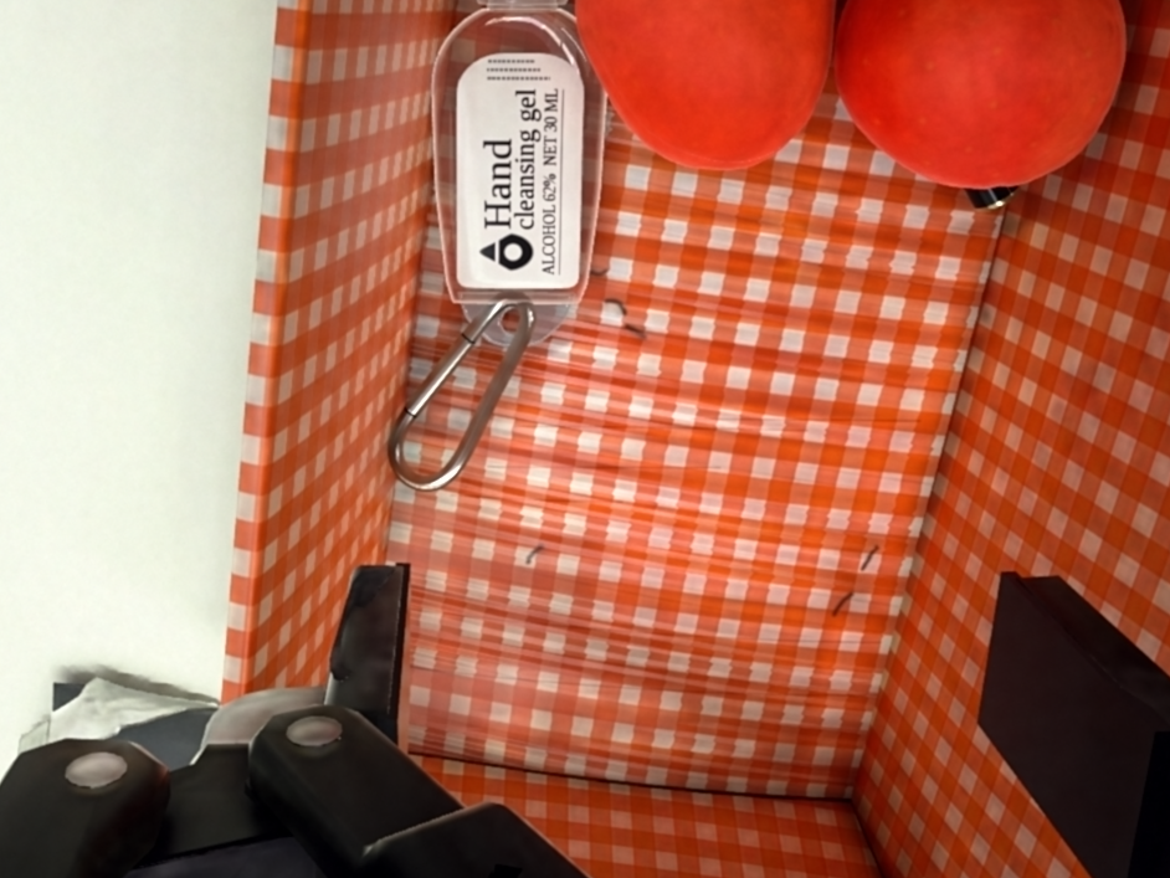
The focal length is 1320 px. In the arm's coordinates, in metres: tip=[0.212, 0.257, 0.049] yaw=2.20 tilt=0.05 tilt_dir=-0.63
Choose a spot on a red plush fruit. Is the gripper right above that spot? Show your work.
Red plush fruit: pixel (934, 81)
Going straight down, the gripper lands at: (610, 331)
Error right in the picture ≈ 0.050 m
Error up in the picture ≈ 0.062 m
Picture right, in the arm's axes = (cos(yaw), sin(yaw)) = (cos(2.20), sin(2.20)) = (-0.589, 0.808)
Picture up, in the arm's axes = (-sin(yaw), cos(yaw)) = (-0.808, -0.589)
Move = error right × picture right + error up × picture up = 0.050 × (-0.589, 0.808) + 0.062 × (-0.808, -0.589) = (-0.080, 0.004) m
Target = tip + move = (0.212, 0.257) + (-0.080, 0.004) = (0.132, 0.261) m
Length of the move = √((-0.080)² + 0.004²) = 0.080 m
Lined up (within 0.02 m)? 0.080 ≥ 0.02, so no
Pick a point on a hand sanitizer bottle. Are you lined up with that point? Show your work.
Hand sanitizer bottle: pixel (523, 75)
Going straight down, the gripper lands at: (610, 331)
Error right in the picture ≈ -0.022 m
Error up in the picture ≈ 0.058 m
Picture right, in the arm's axes = (cos(yaw), sin(yaw)) = (cos(2.20), sin(2.20)) = (-0.589, 0.808)
Picture up, in the arm's axes = (-sin(yaw), cos(yaw)) = (-0.808, -0.589)
Move = error right × picture right + error up × picture up = -0.022 × (-0.589, 0.808) + 0.058 × (-0.808, -0.589) = (-0.034, -0.052) m
Target = tip + move = (0.212, 0.257) + (-0.034, -0.052) = (0.178, 0.205) m
Length of the move = √((-0.034)² + (-0.052)²) = 0.062 m
Lined up (within 0.02 m)? 0.062 ≥ 0.02, so no
